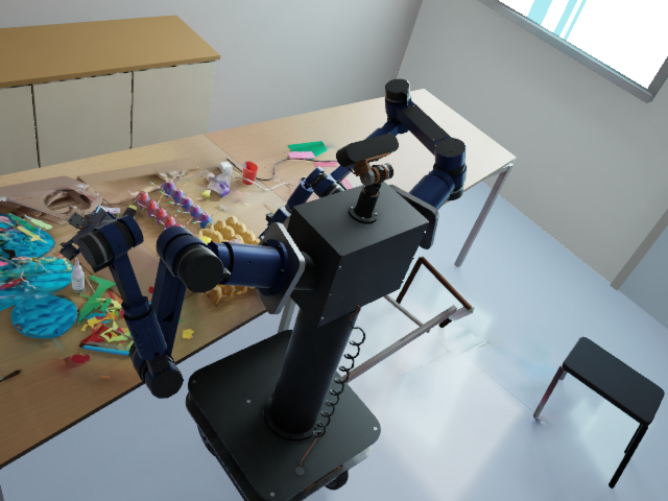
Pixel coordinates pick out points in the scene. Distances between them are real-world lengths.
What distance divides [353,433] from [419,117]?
3.380 ft

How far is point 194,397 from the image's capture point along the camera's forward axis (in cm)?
201.3

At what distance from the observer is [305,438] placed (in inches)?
78.47

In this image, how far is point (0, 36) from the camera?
2488mm

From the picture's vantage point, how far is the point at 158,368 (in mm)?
1335

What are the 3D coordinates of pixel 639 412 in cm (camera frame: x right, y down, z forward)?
(117.0, 62.2, 240.4)

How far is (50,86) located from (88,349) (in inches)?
48.06

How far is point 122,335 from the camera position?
173.1cm

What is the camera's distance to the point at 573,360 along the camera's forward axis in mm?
2527

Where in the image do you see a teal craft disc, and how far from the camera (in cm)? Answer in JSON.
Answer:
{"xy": [30, 237], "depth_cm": 189.5}

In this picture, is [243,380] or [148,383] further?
[243,380]

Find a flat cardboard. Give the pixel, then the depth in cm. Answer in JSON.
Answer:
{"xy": [110, 188], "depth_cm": 215.6}

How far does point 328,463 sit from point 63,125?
5.561 feet

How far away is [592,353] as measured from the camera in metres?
2.585

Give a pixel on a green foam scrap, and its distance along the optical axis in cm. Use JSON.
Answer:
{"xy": [84, 312], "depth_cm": 175.2}

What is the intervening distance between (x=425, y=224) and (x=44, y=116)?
171.3 centimetres

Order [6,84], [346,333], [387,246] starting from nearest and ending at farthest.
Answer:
[387,246]
[346,333]
[6,84]

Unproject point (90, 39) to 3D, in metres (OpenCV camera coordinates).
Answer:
(-1.025, -0.889, 2.636)

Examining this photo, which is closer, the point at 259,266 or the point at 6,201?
the point at 259,266

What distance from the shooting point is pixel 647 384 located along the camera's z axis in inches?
99.50

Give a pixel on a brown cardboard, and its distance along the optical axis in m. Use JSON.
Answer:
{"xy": [54, 196], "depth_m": 2.005}
